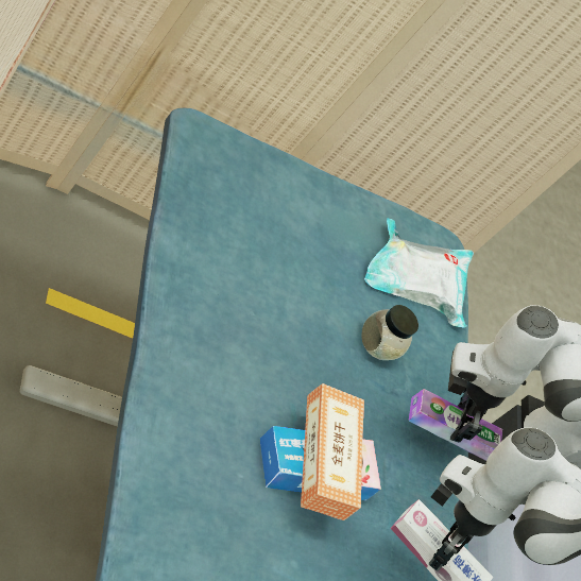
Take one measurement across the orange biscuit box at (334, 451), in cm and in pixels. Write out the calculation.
Physical size ≈ 10.1 cm
Opposite edges: (303, 450), (362, 453)
Size in the image = √((362 - 303)² + (453 - 450)²) = 59 px
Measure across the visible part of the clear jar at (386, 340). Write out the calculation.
Physical size ≈ 9.6 cm
Opposite edges: (368, 317), (399, 356)
Size in the image = √((399 - 368)² + (356 - 317)²) = 50 px
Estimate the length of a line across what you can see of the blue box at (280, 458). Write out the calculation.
Physical size ≈ 10.7 cm
Opposite edges: (279, 489), (283, 427)
Size in the image = √((283 - 279)² + (489 - 427)²) = 62 px
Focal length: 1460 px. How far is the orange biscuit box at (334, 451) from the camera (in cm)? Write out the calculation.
Depth = focal length × physical size / size in the image = 1460 × 10.1 / 59 = 249.9 cm
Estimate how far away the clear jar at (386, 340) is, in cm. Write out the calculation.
Depth = focal length × physical size / size in the image = 1460 × 9.6 / 50 = 280.3 cm
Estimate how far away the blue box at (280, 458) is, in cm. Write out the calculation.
Depth = focal length × physical size / size in the image = 1460 × 10.7 / 62 = 252.0 cm
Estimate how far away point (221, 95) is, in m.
3.305
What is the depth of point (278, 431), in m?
2.512
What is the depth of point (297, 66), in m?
3.216
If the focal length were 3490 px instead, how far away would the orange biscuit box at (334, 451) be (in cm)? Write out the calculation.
Depth = focal length × physical size / size in the image = 3490 × 10.1 / 59 = 597.4 cm
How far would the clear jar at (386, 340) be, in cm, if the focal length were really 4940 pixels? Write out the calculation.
Depth = focal length × physical size / size in the image = 4940 × 9.6 / 50 = 948.5 cm
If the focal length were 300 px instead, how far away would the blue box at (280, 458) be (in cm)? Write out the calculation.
Depth = focal length × physical size / size in the image = 300 × 10.7 / 62 = 51.8 cm
